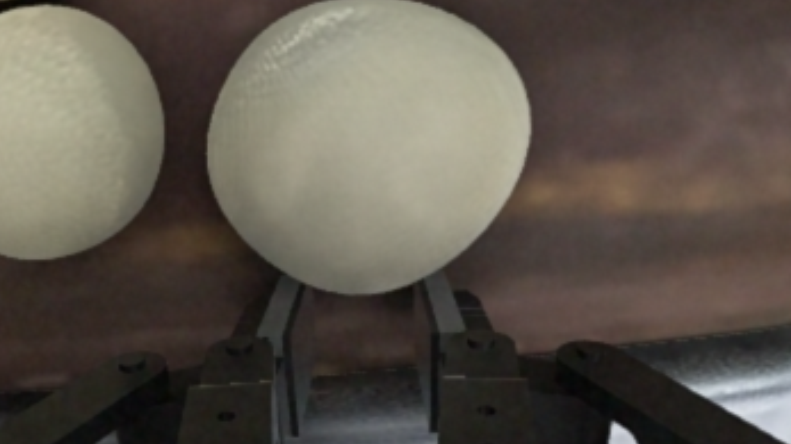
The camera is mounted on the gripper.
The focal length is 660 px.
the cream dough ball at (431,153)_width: 0.060 m
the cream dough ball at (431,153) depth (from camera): 0.117 m
